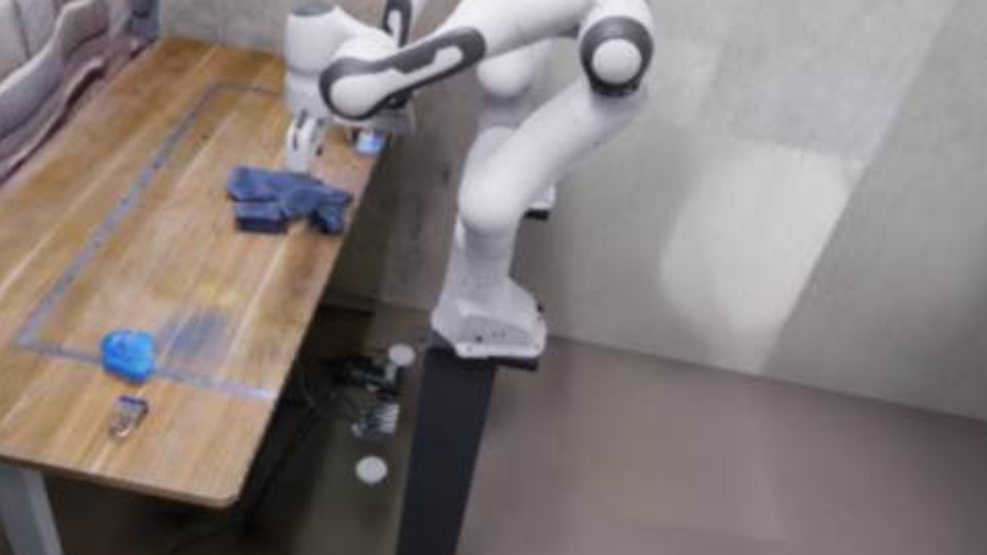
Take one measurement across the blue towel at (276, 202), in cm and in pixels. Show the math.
True size ≈ 25.4 cm
Endpoints: (230, 196), (343, 211)
Size in pixels = √((343 - 230)² + (211 - 196)²) = 114 px
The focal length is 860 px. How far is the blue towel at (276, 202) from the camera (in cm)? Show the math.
Distance = focal length × true size / size in pixels = 860 × 25.4 / 114 = 191.6 cm
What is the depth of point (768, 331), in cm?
284.8
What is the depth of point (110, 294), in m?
1.63
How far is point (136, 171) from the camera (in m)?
1.95
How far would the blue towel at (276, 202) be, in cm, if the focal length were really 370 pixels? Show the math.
Distance = focal length × true size / size in pixels = 370 × 25.4 / 114 = 82.4 cm
